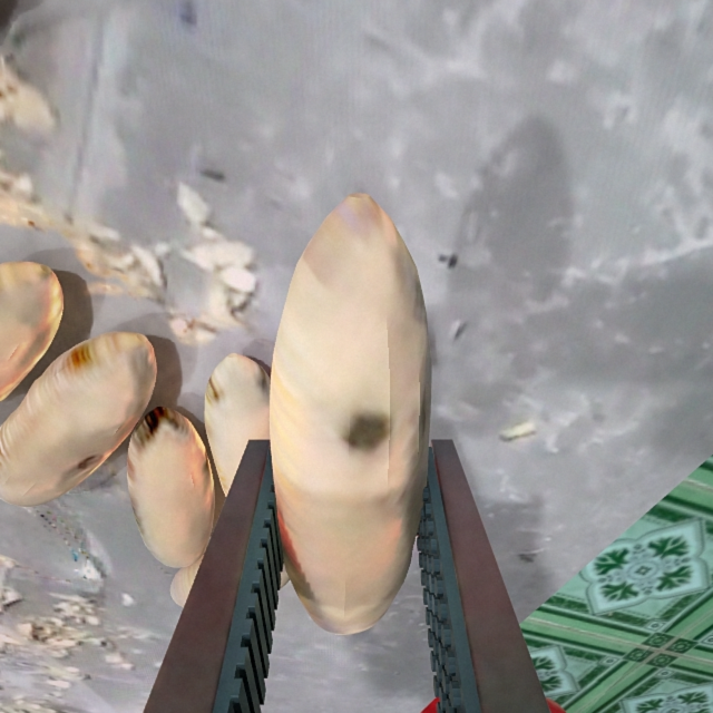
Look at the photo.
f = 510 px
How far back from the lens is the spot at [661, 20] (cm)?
Approximately 12.3 centimeters
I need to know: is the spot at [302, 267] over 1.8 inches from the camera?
Yes
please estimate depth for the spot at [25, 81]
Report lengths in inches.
Approximately 5.1 inches
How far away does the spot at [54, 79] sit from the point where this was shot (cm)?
Approximately 13.0 centimeters
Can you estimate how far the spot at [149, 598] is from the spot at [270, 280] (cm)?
Approximately 18.8 centimeters
